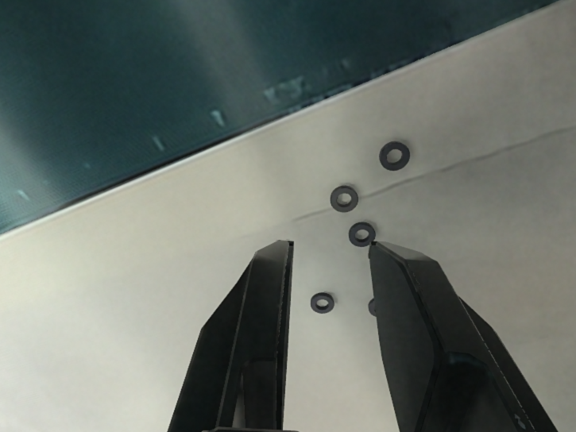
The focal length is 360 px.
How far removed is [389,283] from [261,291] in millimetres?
32

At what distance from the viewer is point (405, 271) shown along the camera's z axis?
75mm

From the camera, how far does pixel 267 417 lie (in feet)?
0.203

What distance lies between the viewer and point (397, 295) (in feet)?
0.255

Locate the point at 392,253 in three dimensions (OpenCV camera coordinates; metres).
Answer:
(0.025, 0.009, 0.087)

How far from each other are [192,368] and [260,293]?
0.017m

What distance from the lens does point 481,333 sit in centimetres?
6.7

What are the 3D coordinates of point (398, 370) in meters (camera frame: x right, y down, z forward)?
(0.023, 0.032, 0.075)

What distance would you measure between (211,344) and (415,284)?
1.56 inches

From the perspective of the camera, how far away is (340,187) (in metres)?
0.122

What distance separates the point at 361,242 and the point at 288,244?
0.040m

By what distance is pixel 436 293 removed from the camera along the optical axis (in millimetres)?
67

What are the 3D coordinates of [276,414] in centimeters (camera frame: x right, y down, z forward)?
(-0.2, 3.4, 6.3)

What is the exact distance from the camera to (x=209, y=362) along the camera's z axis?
0.062 metres

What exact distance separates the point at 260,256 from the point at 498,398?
0.166 ft

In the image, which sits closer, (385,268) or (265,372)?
(265,372)

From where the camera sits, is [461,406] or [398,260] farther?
[398,260]

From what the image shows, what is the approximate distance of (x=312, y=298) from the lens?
14.4 cm

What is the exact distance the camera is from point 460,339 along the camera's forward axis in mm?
57

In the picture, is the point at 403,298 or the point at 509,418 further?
the point at 403,298
